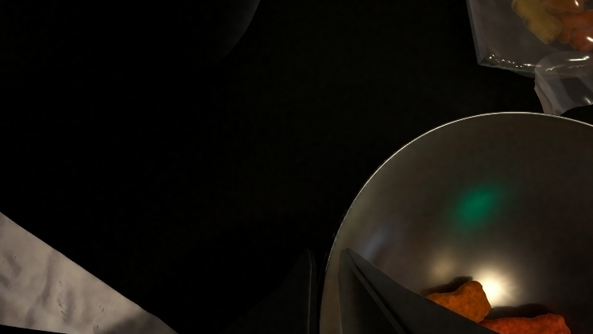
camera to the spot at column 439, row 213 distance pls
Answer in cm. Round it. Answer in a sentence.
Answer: Along the camera's viewing axis, the spot at column 439, row 213 is 16 cm out.
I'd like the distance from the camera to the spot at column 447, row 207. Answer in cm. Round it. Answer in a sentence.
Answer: Measured from the camera, the spot at column 447, row 207 is 16 cm away.
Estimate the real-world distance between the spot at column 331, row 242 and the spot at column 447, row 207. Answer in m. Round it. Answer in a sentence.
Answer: The actual distance between the spot at column 331, row 242 and the spot at column 447, row 207 is close to 0.06 m.
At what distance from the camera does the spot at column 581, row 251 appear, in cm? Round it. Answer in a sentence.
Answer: From the viewpoint of this photo, the spot at column 581, row 251 is 16 cm away.
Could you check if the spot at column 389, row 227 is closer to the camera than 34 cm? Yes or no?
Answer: yes
